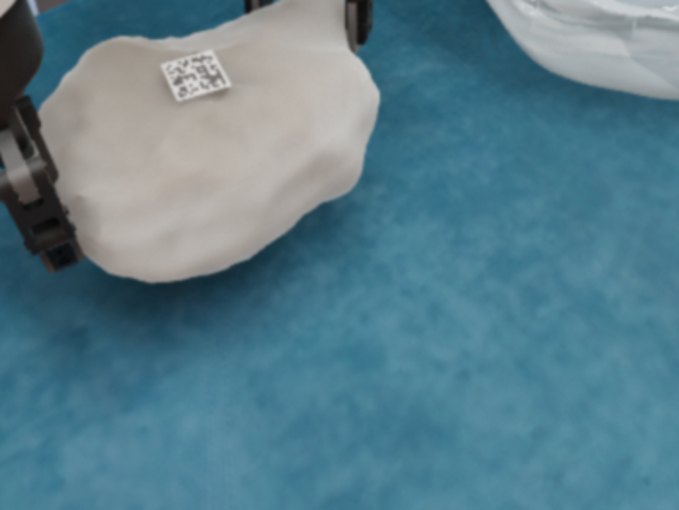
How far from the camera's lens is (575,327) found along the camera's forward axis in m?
0.633

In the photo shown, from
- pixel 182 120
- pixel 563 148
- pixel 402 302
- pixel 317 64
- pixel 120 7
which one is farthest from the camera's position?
pixel 120 7

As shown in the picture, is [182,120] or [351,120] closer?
[182,120]

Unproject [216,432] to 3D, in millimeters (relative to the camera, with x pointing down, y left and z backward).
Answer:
(102, 71, -588)

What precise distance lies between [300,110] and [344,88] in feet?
0.132

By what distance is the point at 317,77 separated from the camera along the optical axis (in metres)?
0.583

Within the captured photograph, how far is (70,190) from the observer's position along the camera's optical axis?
53.4 cm

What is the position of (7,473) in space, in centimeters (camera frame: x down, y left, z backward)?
(12.4, 18.8, -57.2)

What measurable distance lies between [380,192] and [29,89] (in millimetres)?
284

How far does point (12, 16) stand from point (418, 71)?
379 mm

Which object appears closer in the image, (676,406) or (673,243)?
(676,406)

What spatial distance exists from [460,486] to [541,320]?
0.124m

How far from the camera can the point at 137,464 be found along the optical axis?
575 millimetres

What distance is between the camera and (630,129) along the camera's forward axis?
73.6cm

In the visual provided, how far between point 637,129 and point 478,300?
7.51 inches

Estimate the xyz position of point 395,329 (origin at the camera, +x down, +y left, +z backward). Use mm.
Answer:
(45, -34, -632)

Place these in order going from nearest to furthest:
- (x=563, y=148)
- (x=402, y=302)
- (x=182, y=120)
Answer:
(x=182, y=120) < (x=402, y=302) < (x=563, y=148)

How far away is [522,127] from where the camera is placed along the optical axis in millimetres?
738

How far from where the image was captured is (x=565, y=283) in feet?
2.143

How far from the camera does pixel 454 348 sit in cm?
62.4

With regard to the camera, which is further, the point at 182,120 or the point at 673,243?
the point at 673,243

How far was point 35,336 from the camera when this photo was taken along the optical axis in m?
0.630

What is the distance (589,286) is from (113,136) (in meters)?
0.307
